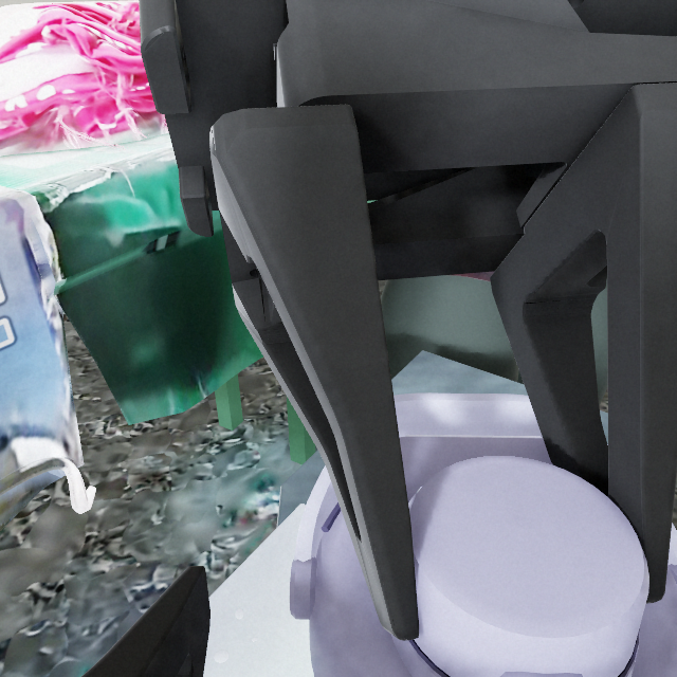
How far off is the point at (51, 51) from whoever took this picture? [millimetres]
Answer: From where the picture was taken, the point at (51, 51) is about 356 mm away.
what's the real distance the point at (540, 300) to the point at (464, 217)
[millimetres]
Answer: The point at (540, 300) and the point at (464, 217) sit about 25 mm from each other.
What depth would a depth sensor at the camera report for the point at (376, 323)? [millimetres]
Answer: The point at (376, 323) lies at roughly 88 mm from the camera.
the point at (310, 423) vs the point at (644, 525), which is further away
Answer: Of the point at (310, 423) and the point at (644, 525), the camera is farther from the point at (310, 423).
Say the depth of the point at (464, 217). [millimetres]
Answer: As far as I can tell, the point at (464, 217) is 139 mm from the camera.
